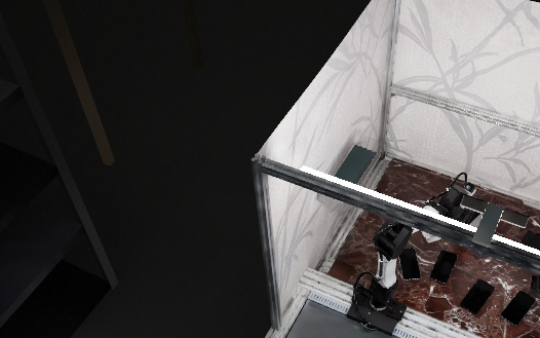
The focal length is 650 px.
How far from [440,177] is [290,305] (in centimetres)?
92.2

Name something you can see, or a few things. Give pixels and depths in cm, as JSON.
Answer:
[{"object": "black phone", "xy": [516, 304], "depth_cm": 241.2}]

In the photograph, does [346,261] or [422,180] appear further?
[422,180]

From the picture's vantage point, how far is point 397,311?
7.897ft

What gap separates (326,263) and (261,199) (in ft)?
2.774

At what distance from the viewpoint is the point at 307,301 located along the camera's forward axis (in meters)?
2.503

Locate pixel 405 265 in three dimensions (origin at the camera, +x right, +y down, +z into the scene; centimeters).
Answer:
(53.4, 38.2, 256.2)

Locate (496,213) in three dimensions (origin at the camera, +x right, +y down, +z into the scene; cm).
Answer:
(55.0, 10.7, 156.9)

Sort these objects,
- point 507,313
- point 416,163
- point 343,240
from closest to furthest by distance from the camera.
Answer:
point 507,313 → point 343,240 → point 416,163

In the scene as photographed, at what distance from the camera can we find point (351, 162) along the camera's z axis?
8.241 ft

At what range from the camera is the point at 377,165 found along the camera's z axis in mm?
3014

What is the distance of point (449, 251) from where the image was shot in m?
2.606

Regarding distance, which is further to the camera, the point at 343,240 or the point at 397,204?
the point at 343,240

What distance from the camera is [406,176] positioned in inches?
113.73

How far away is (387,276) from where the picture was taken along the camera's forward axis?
2.269m

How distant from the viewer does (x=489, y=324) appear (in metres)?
2.378

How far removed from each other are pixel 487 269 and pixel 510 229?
235 millimetres

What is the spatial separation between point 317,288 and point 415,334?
40.8 cm
